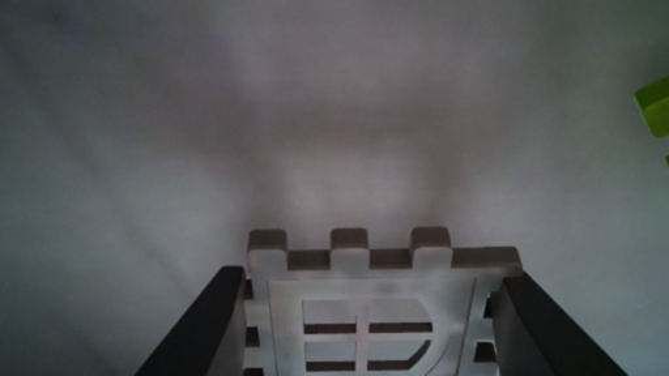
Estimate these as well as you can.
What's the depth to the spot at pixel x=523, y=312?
about 0.108 metres
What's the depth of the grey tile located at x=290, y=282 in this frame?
about 0.120 metres
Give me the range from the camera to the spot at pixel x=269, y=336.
about 0.128 metres
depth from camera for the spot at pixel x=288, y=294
about 0.123 metres
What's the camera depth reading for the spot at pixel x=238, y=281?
about 0.117 metres
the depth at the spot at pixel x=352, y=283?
about 0.121 metres
